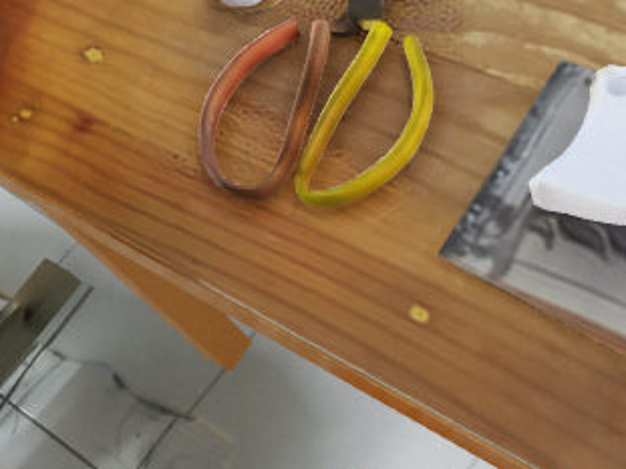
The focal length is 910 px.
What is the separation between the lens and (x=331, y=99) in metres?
0.39

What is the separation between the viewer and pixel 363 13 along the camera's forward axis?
1.368 feet

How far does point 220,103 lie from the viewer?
1.379ft

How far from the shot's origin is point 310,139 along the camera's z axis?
1.268ft

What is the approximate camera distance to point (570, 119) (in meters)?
0.36

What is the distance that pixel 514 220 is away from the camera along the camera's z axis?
1.124 ft

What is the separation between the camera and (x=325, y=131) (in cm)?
39.0

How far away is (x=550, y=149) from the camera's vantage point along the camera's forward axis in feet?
1.16
